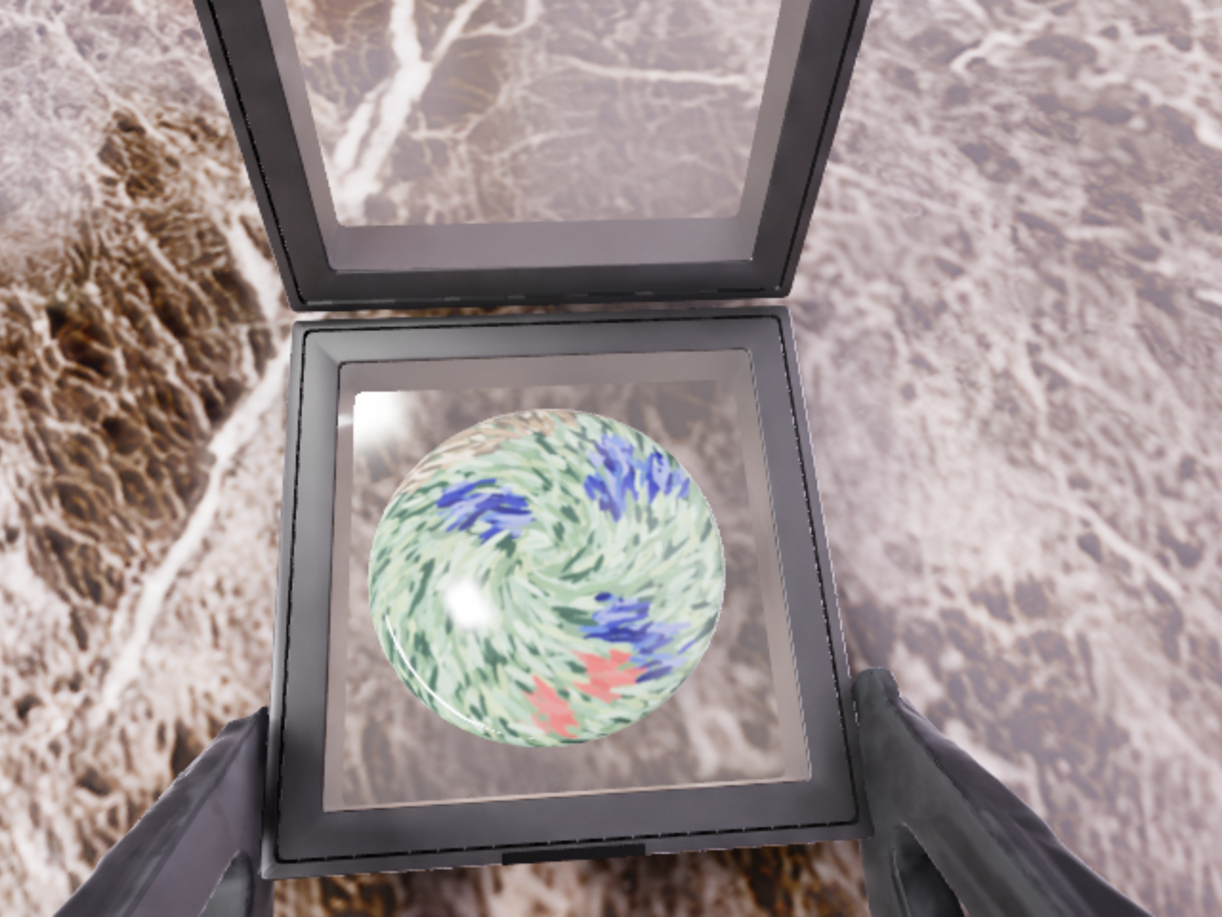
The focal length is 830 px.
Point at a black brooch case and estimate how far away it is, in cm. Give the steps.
Location: (770, 753)
Edges: (275, 601), (832, 564)
Span in pixels = sqrt((832 - 275)^2 + (601 - 564)^2) = 558 px
Physical span ≈ 6.9 cm
Distance = focal length * physical span / span in pixels = 830 * 6.9 / 558 = 10.3 cm
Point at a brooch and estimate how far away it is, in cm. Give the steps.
Location: (550, 614)
Edges: (387, 660), (706, 501)
Span in pixels = sqrt((706 - 387)^2 + (660 - 501)^2) = 356 px
Physical span ≈ 4.3 cm
Distance = focal length * physical span / span in pixels = 830 * 4.3 / 356 = 10.0 cm
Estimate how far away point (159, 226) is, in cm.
14.8
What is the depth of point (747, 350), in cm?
11.6
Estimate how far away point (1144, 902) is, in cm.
11.5
